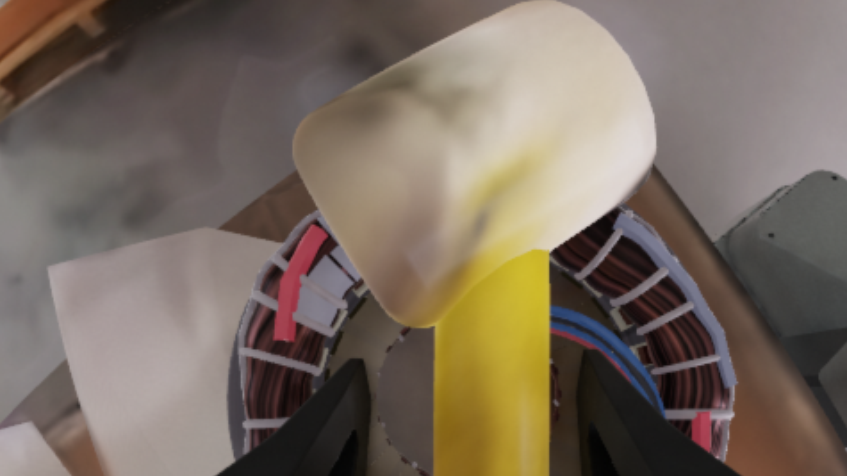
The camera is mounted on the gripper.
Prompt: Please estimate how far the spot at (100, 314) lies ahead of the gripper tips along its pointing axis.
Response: Still 11.6 cm.

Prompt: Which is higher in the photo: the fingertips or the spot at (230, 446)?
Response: In the photo, the fingertips appear higher than the spot at (230, 446).

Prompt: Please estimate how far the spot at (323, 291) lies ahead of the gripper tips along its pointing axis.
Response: Still 1.9 cm.

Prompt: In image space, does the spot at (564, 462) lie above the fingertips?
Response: No.

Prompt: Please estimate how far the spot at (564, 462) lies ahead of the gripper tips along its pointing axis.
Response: Still 4.1 cm.

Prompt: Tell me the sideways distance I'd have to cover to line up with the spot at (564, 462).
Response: It's 3.1 cm to the right.

